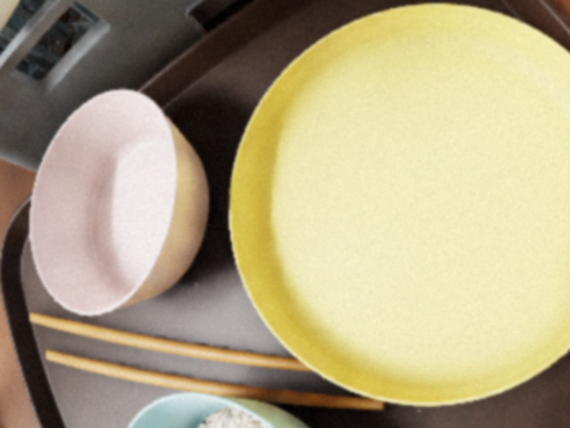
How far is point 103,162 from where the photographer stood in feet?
0.936

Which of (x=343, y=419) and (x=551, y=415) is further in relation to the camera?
(x=343, y=419)

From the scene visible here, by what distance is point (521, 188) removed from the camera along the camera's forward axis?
185 millimetres

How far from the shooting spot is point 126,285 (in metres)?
0.268

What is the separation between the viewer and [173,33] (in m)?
0.267

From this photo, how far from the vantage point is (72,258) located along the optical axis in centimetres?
26.6

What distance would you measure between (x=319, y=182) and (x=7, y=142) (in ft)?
0.697

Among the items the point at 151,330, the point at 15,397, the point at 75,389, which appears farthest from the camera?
the point at 15,397

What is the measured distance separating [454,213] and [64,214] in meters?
0.231

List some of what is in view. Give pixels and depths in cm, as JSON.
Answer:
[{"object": "yellow plate", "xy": [500, 160], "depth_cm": 19.1}]

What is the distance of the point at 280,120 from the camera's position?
23.6cm

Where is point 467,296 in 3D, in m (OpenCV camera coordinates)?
(0.079, 0.037, 0.188)

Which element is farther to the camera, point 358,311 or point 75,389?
point 75,389

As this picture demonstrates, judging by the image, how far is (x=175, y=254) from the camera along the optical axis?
0.220 meters

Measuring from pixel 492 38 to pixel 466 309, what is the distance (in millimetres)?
132

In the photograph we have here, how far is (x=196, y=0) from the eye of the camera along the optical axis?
0.252m

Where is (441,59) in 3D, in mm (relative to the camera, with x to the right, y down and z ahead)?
(76, -79, 212)

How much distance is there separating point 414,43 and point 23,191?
0.323m
